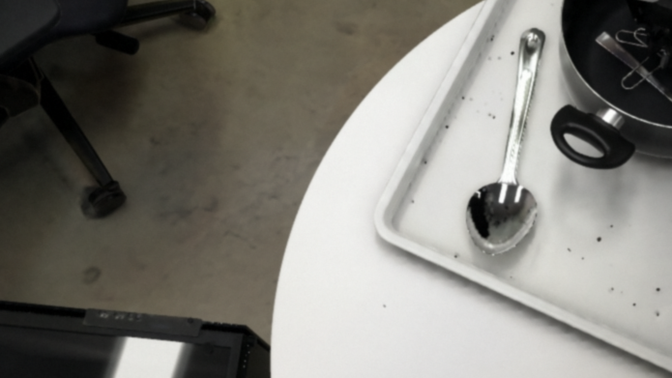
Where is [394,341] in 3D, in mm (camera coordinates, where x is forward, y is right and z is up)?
(1065, 61, -158)

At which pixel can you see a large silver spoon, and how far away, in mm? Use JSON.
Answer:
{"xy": [497, 213], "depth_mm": 1088}

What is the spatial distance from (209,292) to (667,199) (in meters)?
1.008

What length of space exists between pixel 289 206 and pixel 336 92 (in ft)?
0.802

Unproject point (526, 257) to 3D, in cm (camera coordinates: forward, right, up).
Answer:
(106.8, 19.7, -7.1)

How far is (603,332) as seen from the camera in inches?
39.54

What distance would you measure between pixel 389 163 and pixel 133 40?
0.772 metres

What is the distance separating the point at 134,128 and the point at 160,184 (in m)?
0.136

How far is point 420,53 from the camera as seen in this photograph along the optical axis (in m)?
1.179

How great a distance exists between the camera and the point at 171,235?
1.927 metres

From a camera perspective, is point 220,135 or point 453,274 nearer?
point 453,274

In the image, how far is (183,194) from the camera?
1.952 m

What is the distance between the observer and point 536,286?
1056mm

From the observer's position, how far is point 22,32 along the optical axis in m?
1.481

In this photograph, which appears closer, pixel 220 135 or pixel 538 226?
pixel 538 226

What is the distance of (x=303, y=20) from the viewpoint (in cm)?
204.2

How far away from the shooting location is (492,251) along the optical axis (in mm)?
1043

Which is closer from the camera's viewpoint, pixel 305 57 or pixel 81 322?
pixel 81 322
